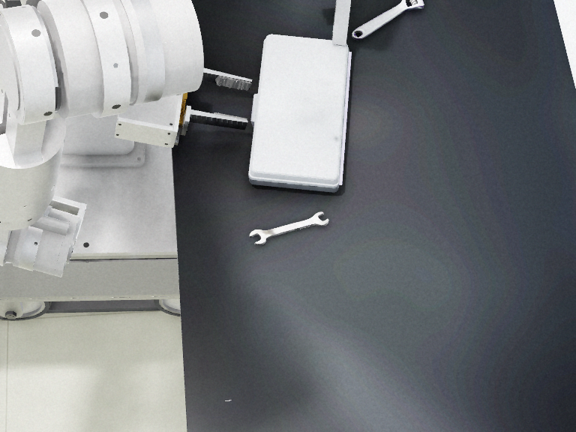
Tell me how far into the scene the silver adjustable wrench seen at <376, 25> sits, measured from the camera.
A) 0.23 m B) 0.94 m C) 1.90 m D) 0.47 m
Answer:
C)
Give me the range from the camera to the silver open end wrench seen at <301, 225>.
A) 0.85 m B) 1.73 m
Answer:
B)
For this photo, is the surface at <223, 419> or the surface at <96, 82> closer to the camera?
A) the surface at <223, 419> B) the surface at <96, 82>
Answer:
B)
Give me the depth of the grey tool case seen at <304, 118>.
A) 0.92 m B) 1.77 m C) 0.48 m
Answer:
B)
